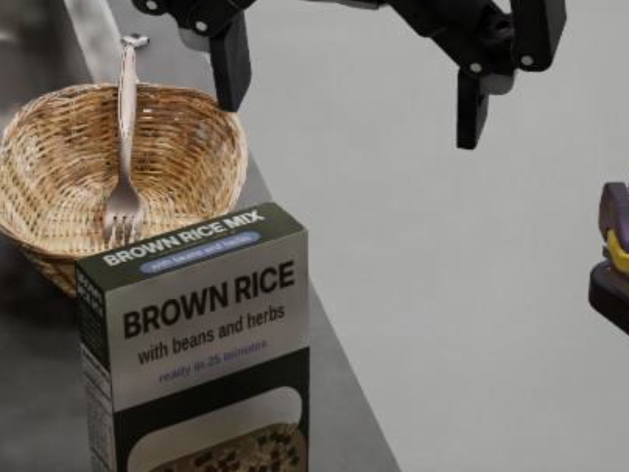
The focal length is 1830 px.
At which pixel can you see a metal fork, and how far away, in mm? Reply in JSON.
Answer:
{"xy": [130, 201], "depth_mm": 1183}

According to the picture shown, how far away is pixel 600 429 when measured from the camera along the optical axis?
2.429 metres

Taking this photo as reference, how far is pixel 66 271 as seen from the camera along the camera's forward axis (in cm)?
106.9

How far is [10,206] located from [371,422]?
282 mm

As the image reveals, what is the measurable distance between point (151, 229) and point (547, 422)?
1362 millimetres

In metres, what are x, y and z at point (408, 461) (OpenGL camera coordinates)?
(0.122, -0.293, -2.368)

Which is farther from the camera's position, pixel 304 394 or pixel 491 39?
pixel 304 394

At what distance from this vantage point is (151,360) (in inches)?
32.44

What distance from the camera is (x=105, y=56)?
1391mm

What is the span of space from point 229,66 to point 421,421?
5.926 feet

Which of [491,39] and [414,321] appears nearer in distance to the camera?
[491,39]

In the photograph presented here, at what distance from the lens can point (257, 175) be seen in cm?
124.3

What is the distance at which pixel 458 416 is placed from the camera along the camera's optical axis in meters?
2.452

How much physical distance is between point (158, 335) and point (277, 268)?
2.52 inches

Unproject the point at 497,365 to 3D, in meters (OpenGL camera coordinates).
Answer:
(0.256, -0.181, -2.556)

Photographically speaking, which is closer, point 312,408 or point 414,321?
point 312,408

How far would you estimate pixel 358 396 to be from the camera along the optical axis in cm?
102.4

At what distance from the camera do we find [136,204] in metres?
1.182
